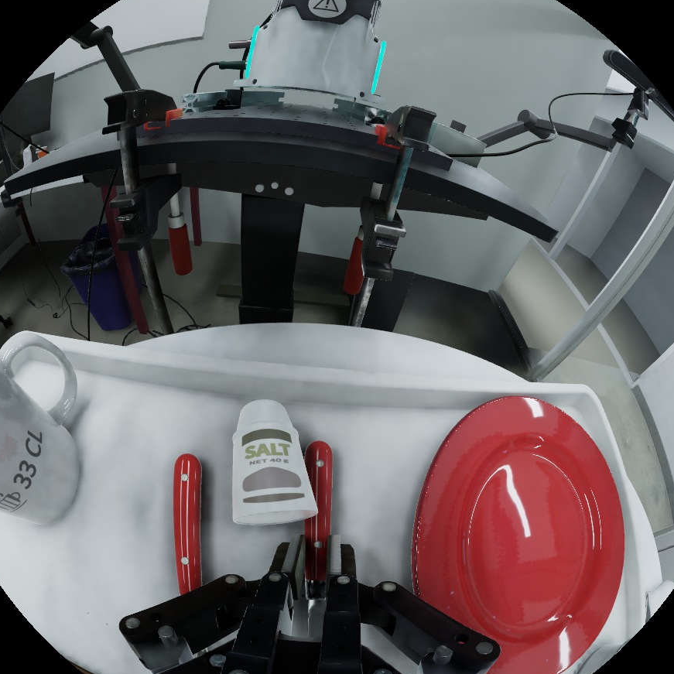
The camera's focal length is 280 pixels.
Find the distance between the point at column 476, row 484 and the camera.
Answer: approximately 17.4 centimetres
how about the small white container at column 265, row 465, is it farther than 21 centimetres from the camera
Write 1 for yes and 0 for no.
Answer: 0
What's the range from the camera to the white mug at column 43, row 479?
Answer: approximately 8.3 centimetres
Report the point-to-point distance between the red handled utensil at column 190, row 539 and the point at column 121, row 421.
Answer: approximately 9.9 centimetres
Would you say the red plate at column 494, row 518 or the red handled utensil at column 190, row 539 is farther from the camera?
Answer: the red plate
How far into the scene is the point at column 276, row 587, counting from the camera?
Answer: approximately 8.0 centimetres
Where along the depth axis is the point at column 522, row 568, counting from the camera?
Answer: approximately 12.8 centimetres
